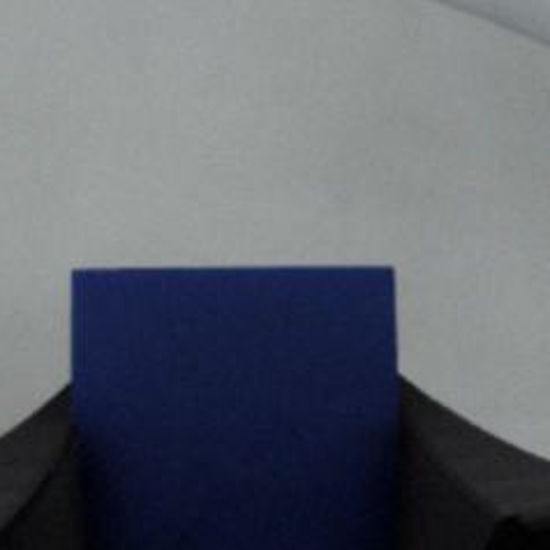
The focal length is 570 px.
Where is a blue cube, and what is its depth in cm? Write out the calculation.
Position in the image: (218, 368)
Edge pixels: (76, 426), (396, 426)
Span in the image = 396 - 76 = 320 px
Actual span ≈ 4.9 cm
Distance from the camera = focal length * actual span / span in the image = 570 * 4.9 / 320 = 8.7 cm
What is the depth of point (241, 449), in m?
0.083
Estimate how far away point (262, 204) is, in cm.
26.1
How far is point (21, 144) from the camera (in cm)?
25.8
